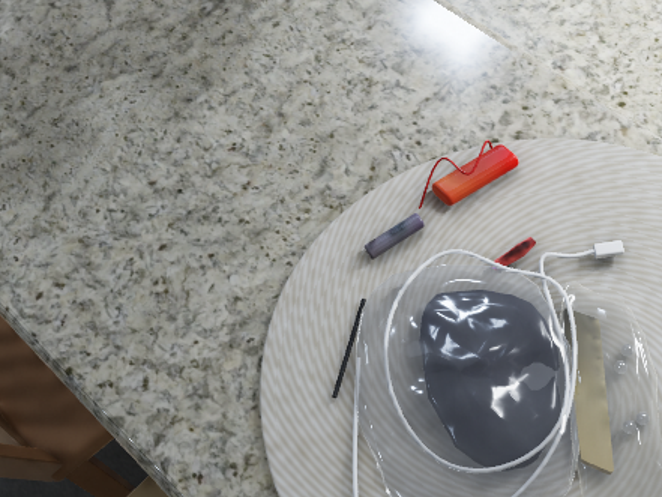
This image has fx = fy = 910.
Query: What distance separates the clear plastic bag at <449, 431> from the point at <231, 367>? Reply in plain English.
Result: Best guess: 18.6 centimetres.
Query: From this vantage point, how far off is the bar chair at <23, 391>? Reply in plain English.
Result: The bar chair at <23, 391> sits about 111.6 centimetres away.
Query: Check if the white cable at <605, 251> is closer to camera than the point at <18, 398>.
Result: Yes
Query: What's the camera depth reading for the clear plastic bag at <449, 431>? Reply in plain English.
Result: 65.1 centimetres or so.
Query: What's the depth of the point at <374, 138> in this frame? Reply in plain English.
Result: Maybe 81.6 centimetres.
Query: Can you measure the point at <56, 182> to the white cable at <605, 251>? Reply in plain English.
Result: I get 48.6 centimetres.
